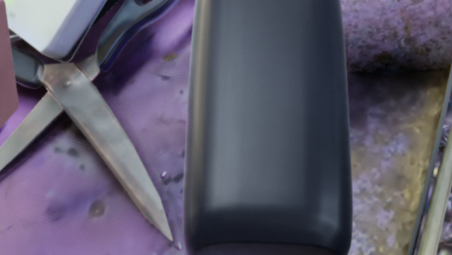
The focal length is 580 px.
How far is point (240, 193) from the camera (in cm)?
9.8
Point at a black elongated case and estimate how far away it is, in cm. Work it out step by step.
Position in the image: (262, 98)
Edges: (188, 92), (348, 97)
Span in the image = √((348 − 188)² + (97 − 92)²) = 160 px
True span ≈ 3.3 cm
Depth = focal length × true span ÷ span in the image = 580 × 3.3 ÷ 160 = 12.0 cm
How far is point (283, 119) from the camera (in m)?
0.11
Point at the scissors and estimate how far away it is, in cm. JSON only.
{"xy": [59, 82], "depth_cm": 32.0}
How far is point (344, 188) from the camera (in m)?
0.10
